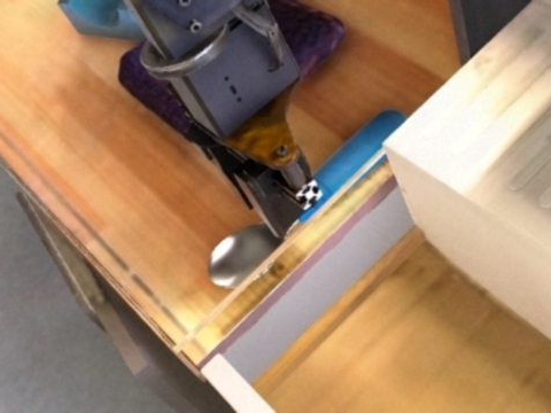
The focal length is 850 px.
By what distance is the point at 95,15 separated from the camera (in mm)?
559

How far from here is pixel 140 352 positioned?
44.5cm

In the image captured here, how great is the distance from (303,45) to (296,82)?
0.380 ft

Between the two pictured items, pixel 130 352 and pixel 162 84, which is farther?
pixel 162 84

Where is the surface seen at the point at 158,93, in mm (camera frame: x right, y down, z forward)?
(-68, -66, 493)

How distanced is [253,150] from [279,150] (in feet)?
0.050

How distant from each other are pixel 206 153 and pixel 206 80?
0.205ft

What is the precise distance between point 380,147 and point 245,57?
0.375 feet

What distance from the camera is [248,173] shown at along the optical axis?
1.196 feet

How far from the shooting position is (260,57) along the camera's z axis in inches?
13.93

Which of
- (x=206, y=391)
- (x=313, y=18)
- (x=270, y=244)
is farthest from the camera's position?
(x=206, y=391)

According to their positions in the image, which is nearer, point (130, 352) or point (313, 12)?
point (130, 352)

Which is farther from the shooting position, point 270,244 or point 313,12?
point 313,12

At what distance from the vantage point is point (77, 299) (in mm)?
468

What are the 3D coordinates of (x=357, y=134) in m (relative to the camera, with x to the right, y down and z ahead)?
(0.043, -0.038, 0.444)

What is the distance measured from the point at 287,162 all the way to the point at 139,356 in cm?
16.2

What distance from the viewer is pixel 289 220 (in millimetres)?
403

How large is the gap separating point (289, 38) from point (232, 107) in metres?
0.139

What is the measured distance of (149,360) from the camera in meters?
0.454

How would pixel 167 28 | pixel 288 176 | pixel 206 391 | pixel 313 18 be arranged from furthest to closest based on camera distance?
pixel 206 391
pixel 313 18
pixel 288 176
pixel 167 28

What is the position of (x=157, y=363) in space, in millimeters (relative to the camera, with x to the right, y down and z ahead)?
(-66, 88, 475)

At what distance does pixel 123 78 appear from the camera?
0.515m

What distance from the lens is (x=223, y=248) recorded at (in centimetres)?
43.2
